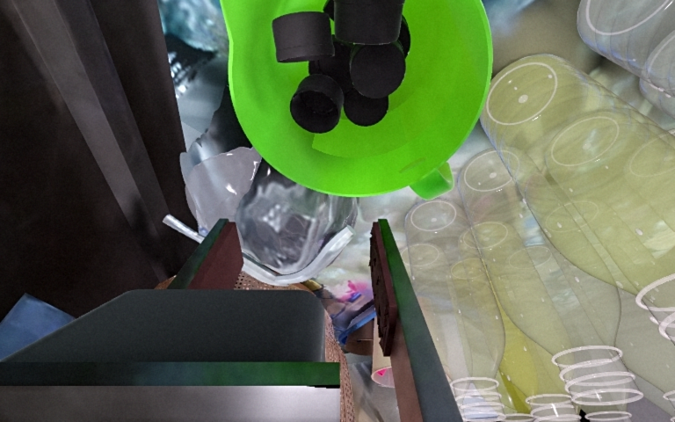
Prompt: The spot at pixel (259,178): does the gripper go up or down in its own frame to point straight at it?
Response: down

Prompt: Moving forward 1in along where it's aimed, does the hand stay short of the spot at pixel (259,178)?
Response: Yes

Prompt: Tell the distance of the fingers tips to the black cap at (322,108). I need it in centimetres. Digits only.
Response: 12.3

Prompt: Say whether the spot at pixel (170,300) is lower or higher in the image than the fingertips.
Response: Lower

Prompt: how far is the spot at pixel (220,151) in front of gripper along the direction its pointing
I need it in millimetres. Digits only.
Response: 110

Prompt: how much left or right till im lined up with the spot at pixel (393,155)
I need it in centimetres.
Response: right by 5.1

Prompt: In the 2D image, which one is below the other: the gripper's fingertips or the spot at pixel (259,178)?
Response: The gripper's fingertips

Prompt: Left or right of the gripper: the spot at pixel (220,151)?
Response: left

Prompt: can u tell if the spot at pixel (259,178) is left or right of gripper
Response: left

